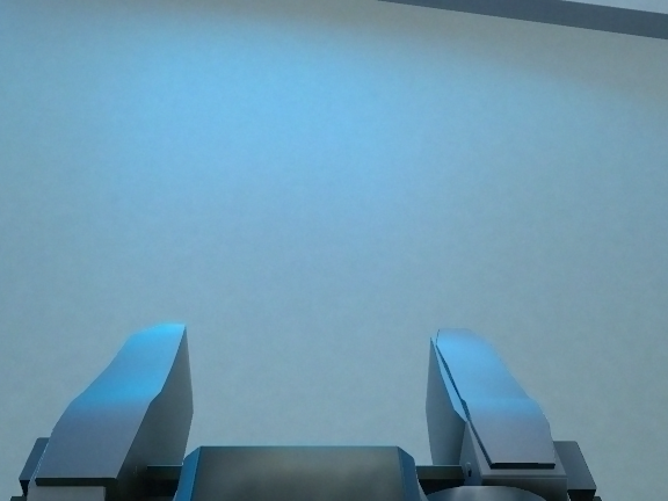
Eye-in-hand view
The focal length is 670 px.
> Now determine: pixel (166, 400) or pixel (278, 458), which is farther from the camera?
Pixel (166, 400), by depth.
> depth from camera for pixel (66, 480)
Use cm.
10.3 cm from the camera.
> is pixel (114, 498) further away than 6 cm from cam
Answer yes or no.
Yes
> Is the camera more than 7 cm away from pixel (129, 353)? Answer yes or no.
Yes
> How much distance lies between pixel (114, 498) and pixel (434, 471), point to point in cm?
Just about 5.4 cm.
> Calculate the distance from pixel (278, 458) to pixel (129, 353). Use cm.
Close to 6.5 cm.
